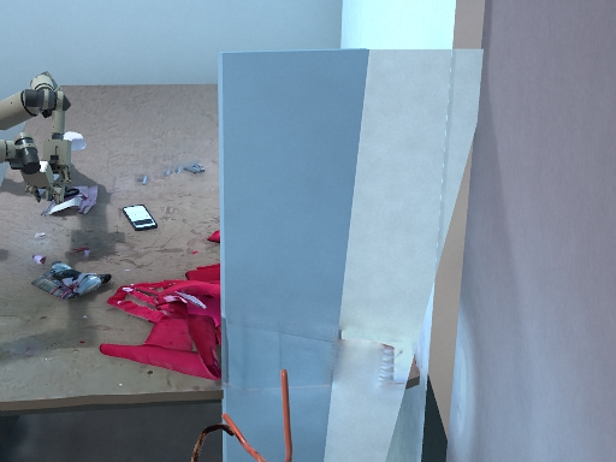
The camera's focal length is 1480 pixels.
The depth at the orange cord at [231, 426] is 12.4 feet.
Pixel [202, 126] lies at roughly 18.8 feet from the camera.
Relative to the camera, the red fabric offcut at [130, 304] sits at a depth of 14.8 feet.
The depth of pixel [5, 119] is 16.4 feet.
